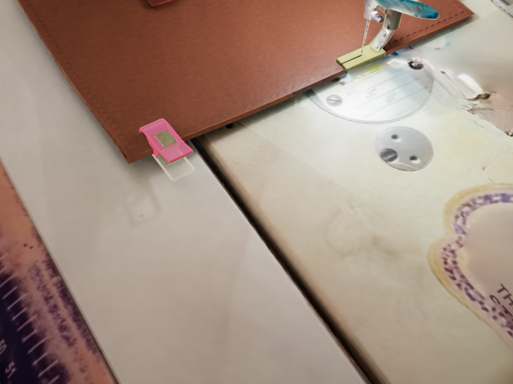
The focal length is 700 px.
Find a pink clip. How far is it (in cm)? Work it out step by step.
Pixel: (174, 166)
Edges: (150, 123), (188, 174)
Apparent size = √((188 - 150)² + (174 - 123)²) = 64 px
Physical size ≈ 2.7 cm
Depth = focal length · physical size / apparent size = 700 · 2.7 / 64 = 29.5 cm
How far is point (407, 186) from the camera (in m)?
0.286
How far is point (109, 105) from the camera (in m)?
0.298
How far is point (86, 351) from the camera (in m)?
0.243
